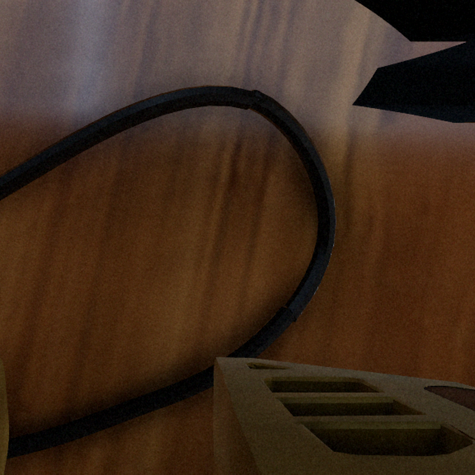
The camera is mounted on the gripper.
how much to move the arm left or right and up or down so it lines up with the black probe cable at (x=108, y=122)
Report lengths in millimeters.
left 1 millimeter, up 33 millimeters
In the wrist camera image, what side-to-side and up-down translation aligns the tool tip with the spot at (x=78, y=439) in millimeters?
left 8 millimeters, down 24 millimeters
What's the left-right separation from the fingertips to the spot at (x=200, y=221) in millimeters?
right 15 millimeters
tcp to the black probe cable at (x=108, y=122) along the approach axis, how far
Report lengths in millimeters.
28 millimeters
On which side, left or right, of the fingers is the spot at (x=388, y=315)?
right
